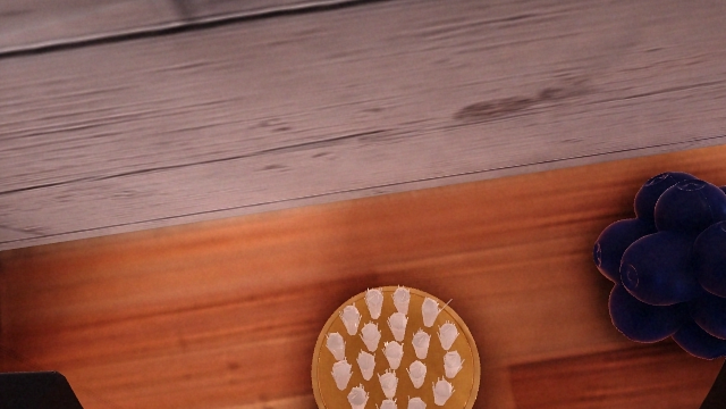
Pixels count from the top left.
What is the distance between the camera and the surface at (690, 276) (centimetres)? Leave out the unit.
Answer: 15
I'd like the distance from the camera to the surface at (719, 217). Use centimetres. Leave out the unit.
Answer: 15
The surface at (708, 230): more than 6 cm from the lens or not?
Answer: Yes
